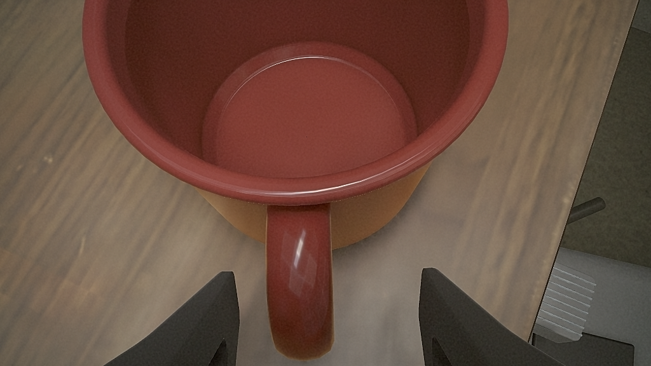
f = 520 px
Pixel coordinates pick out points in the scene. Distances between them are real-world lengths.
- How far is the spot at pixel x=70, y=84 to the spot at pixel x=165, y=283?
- approx. 8.8 centimetres
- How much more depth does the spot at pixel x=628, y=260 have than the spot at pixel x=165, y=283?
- approx. 87.0 centimetres
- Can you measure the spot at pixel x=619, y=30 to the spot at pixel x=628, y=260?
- approx. 99.7 centimetres
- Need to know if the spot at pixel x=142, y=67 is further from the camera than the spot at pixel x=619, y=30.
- no
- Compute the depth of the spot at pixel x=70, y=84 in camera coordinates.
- approx. 19.8 centimetres
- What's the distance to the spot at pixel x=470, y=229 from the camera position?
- approx. 17.6 centimetres
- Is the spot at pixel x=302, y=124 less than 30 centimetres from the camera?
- yes
